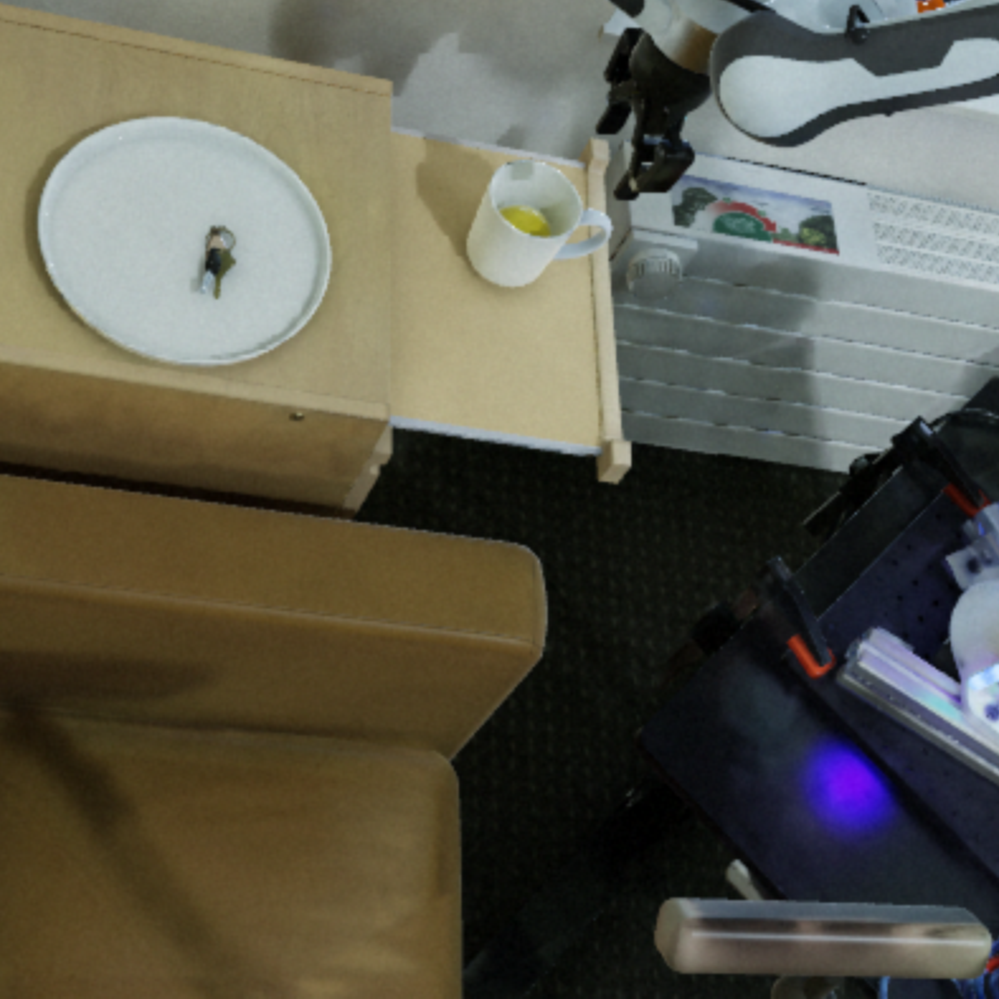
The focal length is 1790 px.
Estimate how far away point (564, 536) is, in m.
2.428
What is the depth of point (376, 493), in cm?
238.1
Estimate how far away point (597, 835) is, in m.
2.148
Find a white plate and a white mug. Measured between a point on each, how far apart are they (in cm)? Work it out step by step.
White plate: pixel (105, 206), depth: about 160.4 cm
White mug: pixel (523, 252), depth: about 167.2 cm
Gap in the image plane: about 38.3 cm
Depth gap = 167.2 - 160.4 = 6.8 cm
Straight-line distance = sqrt(gap in the image plane^2 + depth gap^2) = sqrt(38.3^2 + 6.8^2) = 38.9 cm
